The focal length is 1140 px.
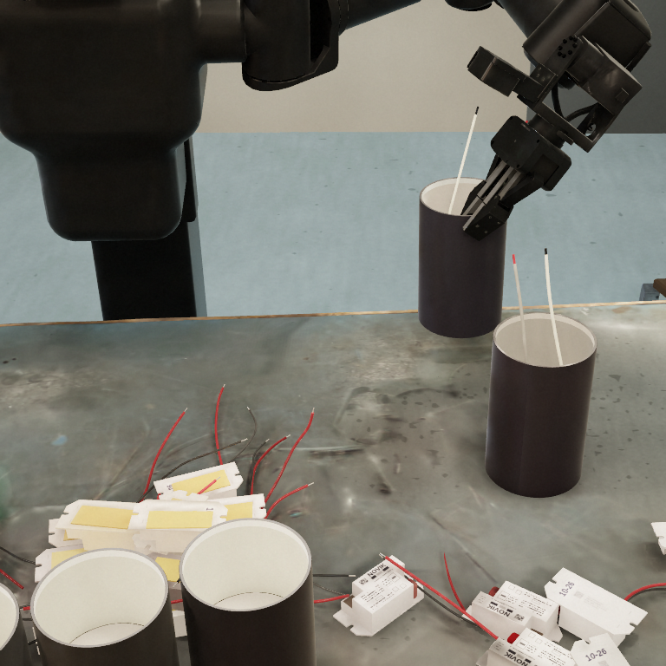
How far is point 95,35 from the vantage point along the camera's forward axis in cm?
133.2

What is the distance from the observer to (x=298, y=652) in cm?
90.5

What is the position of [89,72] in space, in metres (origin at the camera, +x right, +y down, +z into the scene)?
(-0.289, -0.310, 1.360)

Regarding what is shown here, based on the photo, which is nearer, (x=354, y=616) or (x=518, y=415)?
(x=354, y=616)

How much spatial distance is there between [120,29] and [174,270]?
19.63 inches

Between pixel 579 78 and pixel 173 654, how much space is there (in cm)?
74.4

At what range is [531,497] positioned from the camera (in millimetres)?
1206

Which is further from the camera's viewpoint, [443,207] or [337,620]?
[443,207]

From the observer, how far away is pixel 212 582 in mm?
959

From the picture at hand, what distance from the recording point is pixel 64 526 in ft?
3.61

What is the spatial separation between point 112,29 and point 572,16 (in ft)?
1.73

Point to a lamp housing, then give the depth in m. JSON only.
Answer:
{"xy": [270, 570], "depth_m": 0.967}

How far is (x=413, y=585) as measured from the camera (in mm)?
1066

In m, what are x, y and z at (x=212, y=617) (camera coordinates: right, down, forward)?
(-0.091, 0.215, 0.864)

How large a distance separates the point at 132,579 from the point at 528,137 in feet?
2.14

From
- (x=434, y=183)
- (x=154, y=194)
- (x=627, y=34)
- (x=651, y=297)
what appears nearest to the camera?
(x=627, y=34)

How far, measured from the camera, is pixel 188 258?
1.75m

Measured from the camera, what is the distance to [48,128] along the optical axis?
4.601 ft

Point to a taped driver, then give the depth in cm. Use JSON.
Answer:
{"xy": [244, 511], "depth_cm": 115.5}
